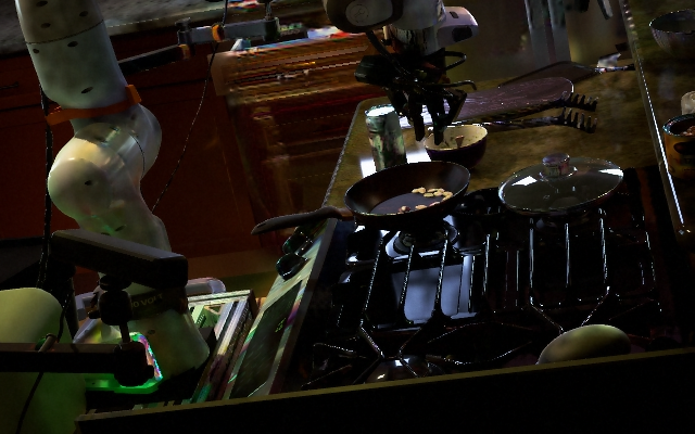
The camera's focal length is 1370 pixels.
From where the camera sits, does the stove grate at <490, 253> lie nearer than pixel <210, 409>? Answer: No
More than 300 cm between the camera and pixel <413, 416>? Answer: No
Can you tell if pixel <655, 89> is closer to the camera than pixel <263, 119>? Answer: Yes
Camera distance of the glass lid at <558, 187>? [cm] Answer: About 205 cm
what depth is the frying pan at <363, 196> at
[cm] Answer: About 219 cm
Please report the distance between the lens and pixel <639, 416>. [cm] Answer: About 118 cm
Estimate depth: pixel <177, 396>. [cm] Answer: About 200 cm
